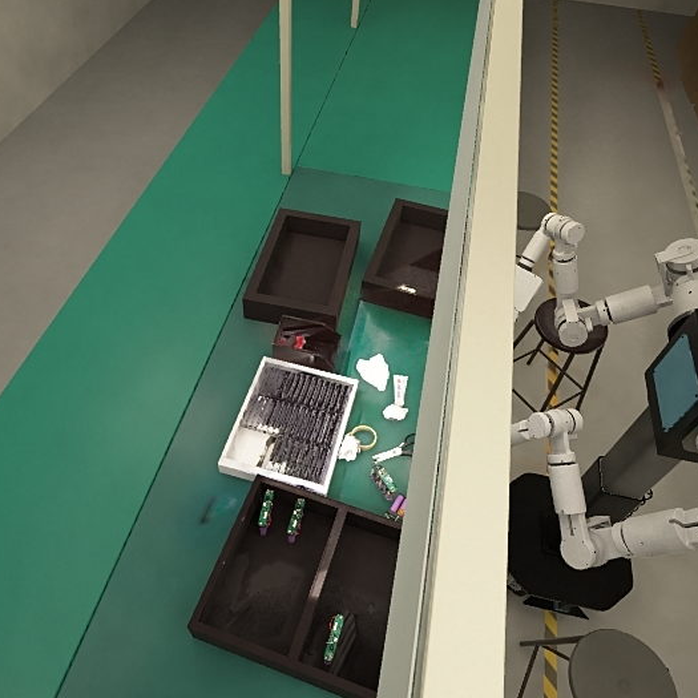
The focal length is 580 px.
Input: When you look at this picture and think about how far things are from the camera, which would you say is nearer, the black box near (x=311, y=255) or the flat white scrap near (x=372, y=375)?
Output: the flat white scrap
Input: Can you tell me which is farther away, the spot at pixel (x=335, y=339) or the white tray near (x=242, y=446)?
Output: The spot at pixel (x=335, y=339) is further away.
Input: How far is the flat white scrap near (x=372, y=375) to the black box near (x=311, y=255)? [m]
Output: 0.67m
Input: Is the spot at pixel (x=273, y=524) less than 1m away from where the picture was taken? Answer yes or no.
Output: No.
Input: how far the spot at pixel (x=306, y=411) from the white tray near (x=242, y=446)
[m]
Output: Straight line: 0.25m.
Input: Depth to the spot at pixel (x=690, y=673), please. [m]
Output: It's about 2.34m away.
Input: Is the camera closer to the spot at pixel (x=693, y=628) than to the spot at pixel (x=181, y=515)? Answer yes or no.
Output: No.
